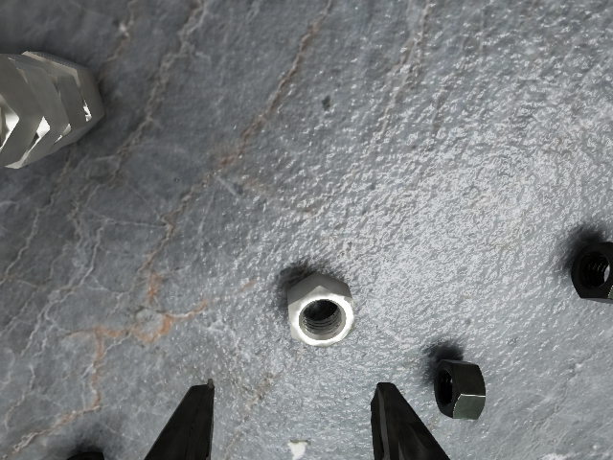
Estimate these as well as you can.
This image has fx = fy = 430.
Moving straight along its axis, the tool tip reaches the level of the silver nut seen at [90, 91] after 7 cm.
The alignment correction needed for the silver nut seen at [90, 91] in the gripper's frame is 6 cm left and 6 cm up.
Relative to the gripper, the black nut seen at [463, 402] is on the right.
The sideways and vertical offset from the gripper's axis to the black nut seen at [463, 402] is 6 cm right and 5 cm down.
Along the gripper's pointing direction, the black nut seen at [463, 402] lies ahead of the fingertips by 4 cm.
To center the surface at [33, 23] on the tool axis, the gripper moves 7 cm left and 7 cm up.
